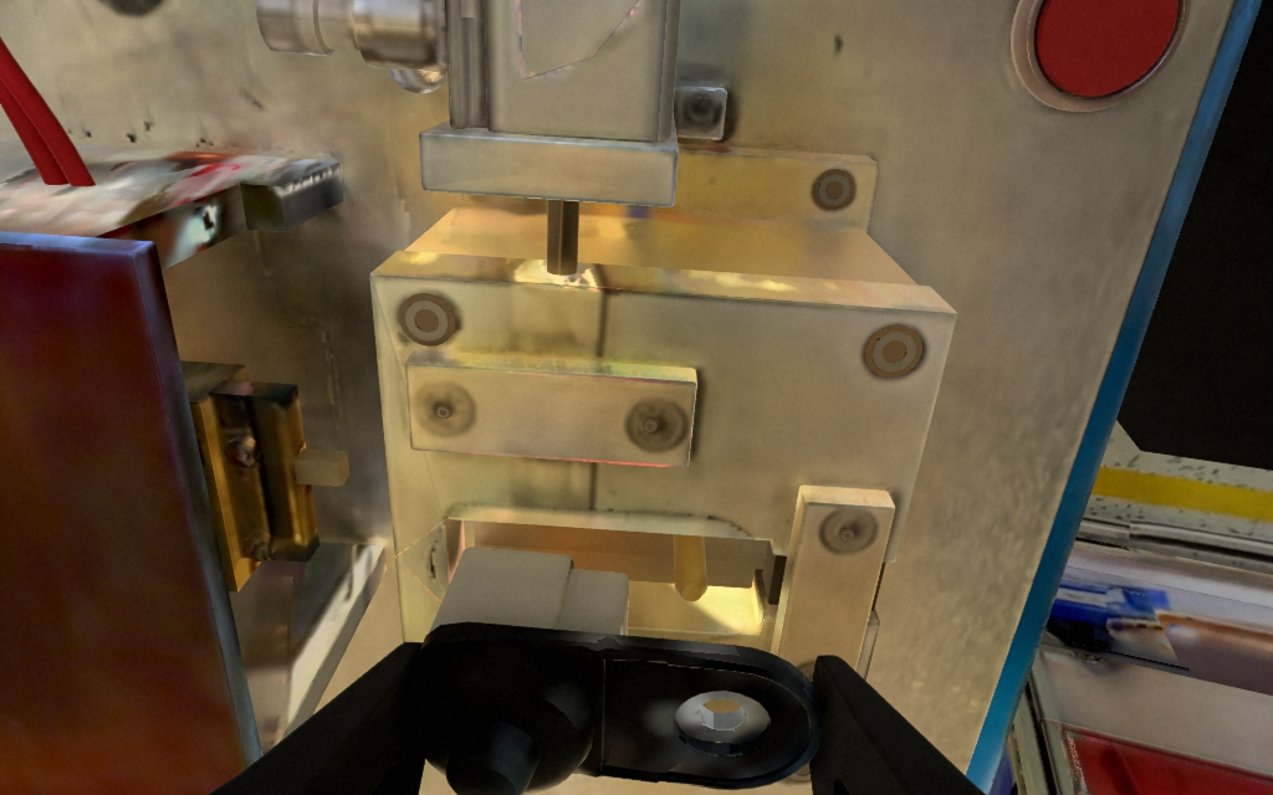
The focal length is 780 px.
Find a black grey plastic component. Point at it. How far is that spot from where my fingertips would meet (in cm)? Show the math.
Where the fingertips would meet: pixel (620, 683), depth ≈ 10.6 cm
Black grey plastic component: pixel (497, 698), depth ≈ 9.3 cm
Ahead = object depth - fingertip depth = 9.3 - 10.6 = -1.3 cm
Right of the fingertips ≈ -1.4 cm
Down from the fingertips ≈ -0.3 cm
Total distance = sqrt(ahead^2 + right^2 + down^2) = sqrt((-1.3)^2 + (-1.4)^2 + (-0.3)^2) = 1.9 cm
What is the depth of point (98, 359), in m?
0.100
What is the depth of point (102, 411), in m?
0.103
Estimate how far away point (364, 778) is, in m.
0.081
